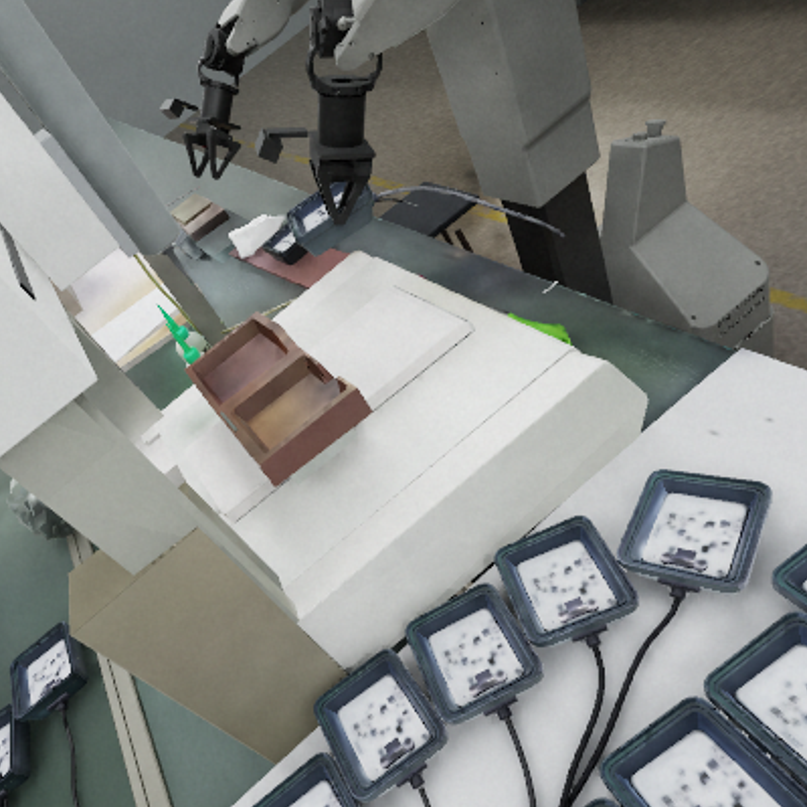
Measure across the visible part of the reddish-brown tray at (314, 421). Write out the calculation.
Real size ≈ 12.4 cm
Opposite edges: (232, 433), (319, 364)
Size in pixels = √((319 - 232)² + (433 - 364)²) = 111 px
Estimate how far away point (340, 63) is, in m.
0.728
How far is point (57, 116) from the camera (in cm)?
56.6
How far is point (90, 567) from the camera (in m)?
0.554
